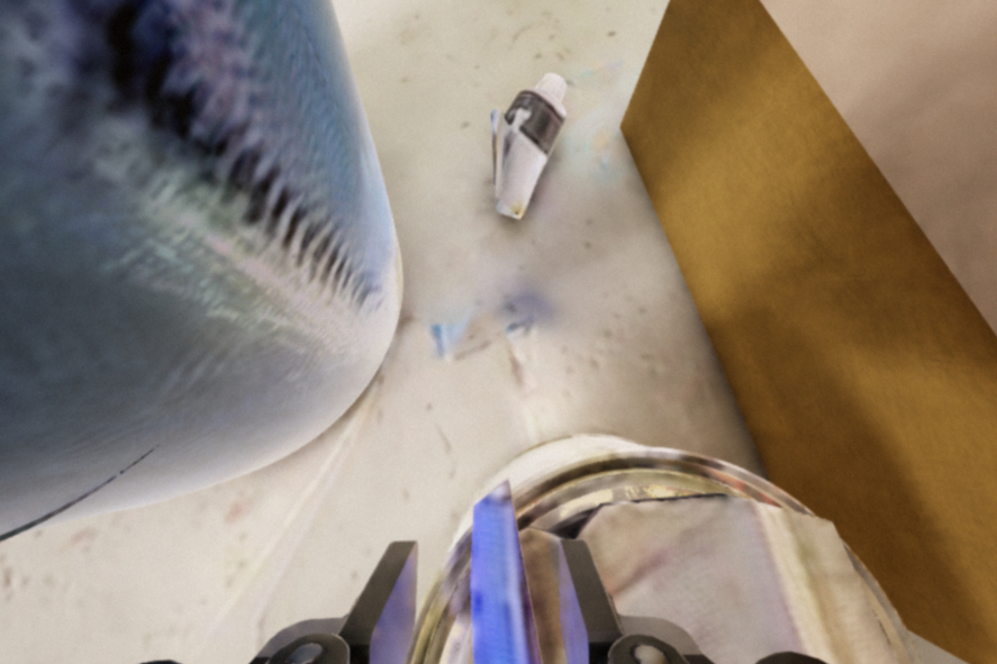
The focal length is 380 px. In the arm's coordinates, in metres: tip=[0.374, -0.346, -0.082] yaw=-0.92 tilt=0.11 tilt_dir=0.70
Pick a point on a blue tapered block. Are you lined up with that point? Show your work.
Blue tapered block: pixel (495, 552)
Where the gripper would land: (489, 571)
Offset right in the picture ≈ 0.001 m
Offset up in the picture ≈ 0.005 m
Picture right, in the arm's axes = (cos(yaw), sin(yaw)) = (cos(-0.92), sin(-0.92)) = (0.606, -0.796)
Picture up, in the arm's axes = (-sin(yaw), cos(yaw)) = (0.796, 0.606)
Move = offset right × picture right + offset up × picture up = 0.001 × (0.606, -0.796) + 0.005 × (0.796, 0.606) = (0.005, 0.002) m
New position = tip + move = (0.374, -0.346) + (0.005, 0.002) = (0.379, -0.344) m
Length of the move = √(0.005² + 0.002²) = 0.005 m
Lined up (within 0.02 m)? 0.005 < 0.02, so yes
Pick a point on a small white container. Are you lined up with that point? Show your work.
Small white container: pixel (518, 135)
Where the gripper would land: (489, 571)
Offset right in the picture ≈ 0.012 m
Offset up in the picture ≈ 0.198 m
Picture right, in the arm's axes = (cos(yaw), sin(yaw)) = (cos(-0.92), sin(-0.92)) = (0.606, -0.796)
Picture up, in the arm's axes = (-sin(yaw), cos(yaw)) = (0.796, 0.606)
Move = offset right × picture right + offset up × picture up = 0.012 × (0.606, -0.796) + 0.198 × (0.796, 0.606) = (0.165, 0.110) m
New position = tip + move = (0.374, -0.346) + (0.165, 0.110) = (0.539, -0.236) m
Length of the move = √(0.165² + 0.110²) = 0.198 m
Lined up (within 0.02 m)? 0.198 ≥ 0.02, so no
